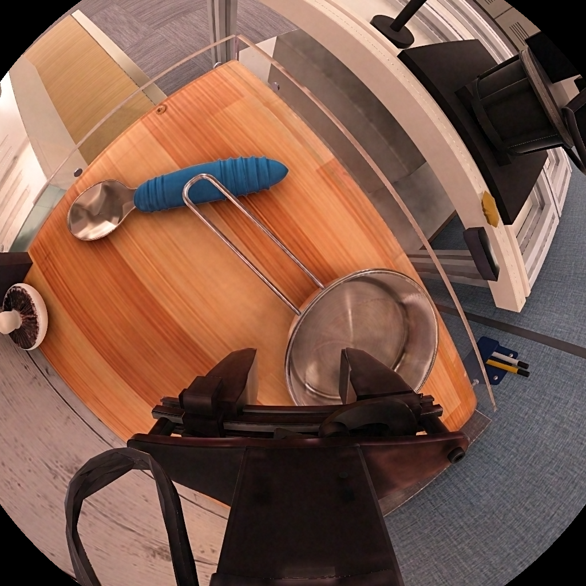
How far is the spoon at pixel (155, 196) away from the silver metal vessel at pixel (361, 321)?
about 14.5 cm
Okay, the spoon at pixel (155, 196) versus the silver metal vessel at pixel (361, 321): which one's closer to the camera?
the spoon
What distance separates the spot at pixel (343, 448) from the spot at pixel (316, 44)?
about 53.1 cm
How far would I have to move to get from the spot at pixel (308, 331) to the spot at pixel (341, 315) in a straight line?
about 2.3 cm
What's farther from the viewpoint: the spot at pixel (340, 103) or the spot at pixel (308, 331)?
the spot at pixel (340, 103)
